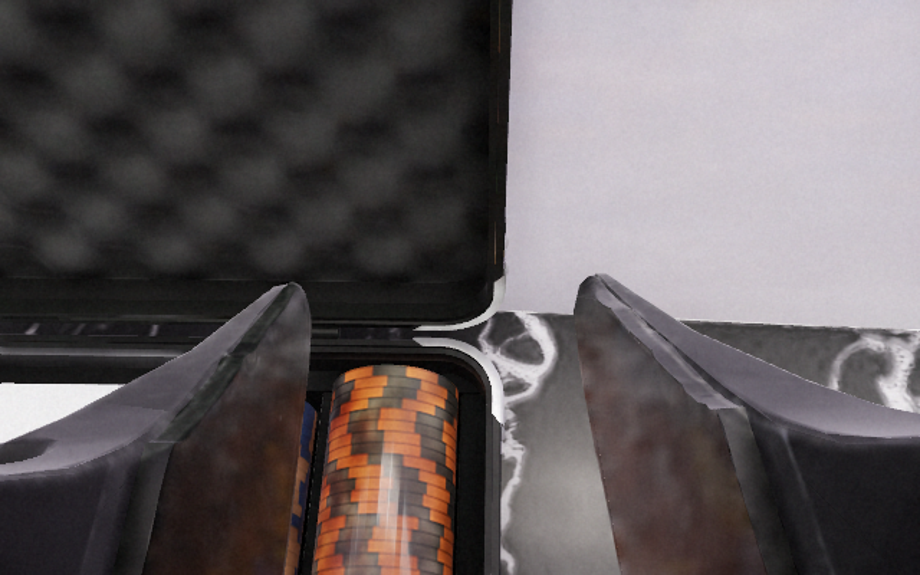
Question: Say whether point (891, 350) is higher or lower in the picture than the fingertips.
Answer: lower

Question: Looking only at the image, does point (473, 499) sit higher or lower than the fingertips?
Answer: lower

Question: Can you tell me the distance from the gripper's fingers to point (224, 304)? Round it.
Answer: 0.13 meters

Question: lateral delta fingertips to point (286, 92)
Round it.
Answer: left 0.04 meters

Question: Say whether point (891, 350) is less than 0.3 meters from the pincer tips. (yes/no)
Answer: yes

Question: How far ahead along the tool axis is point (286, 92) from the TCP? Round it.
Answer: 0.07 meters

